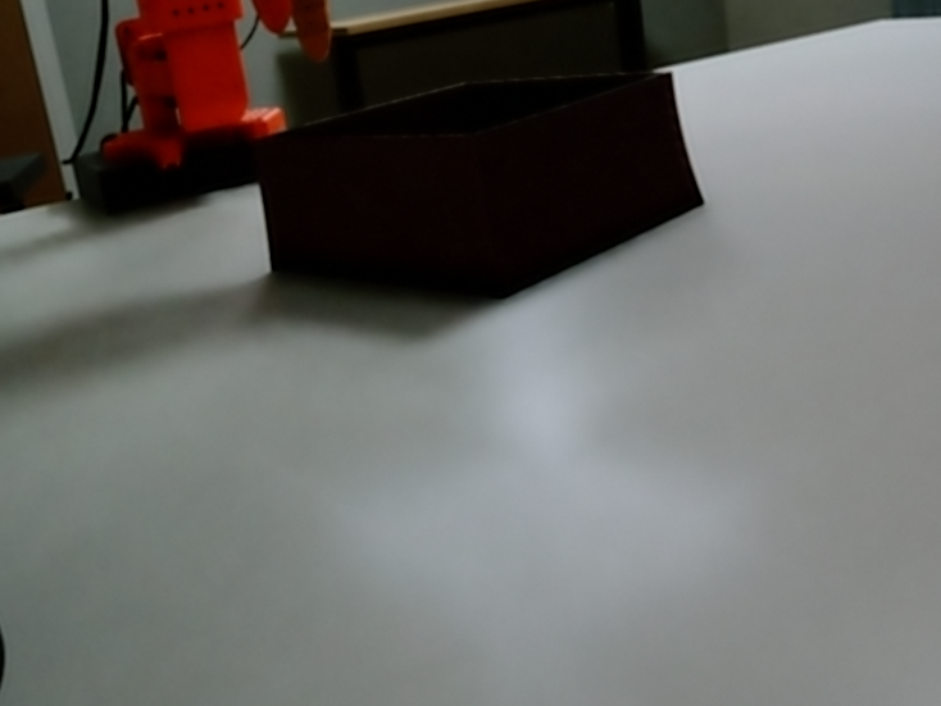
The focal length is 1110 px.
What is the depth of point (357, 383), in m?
0.30
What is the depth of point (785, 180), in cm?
44.5
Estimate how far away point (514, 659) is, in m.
0.17
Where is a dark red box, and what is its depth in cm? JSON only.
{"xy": [554, 146], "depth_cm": 36.6}
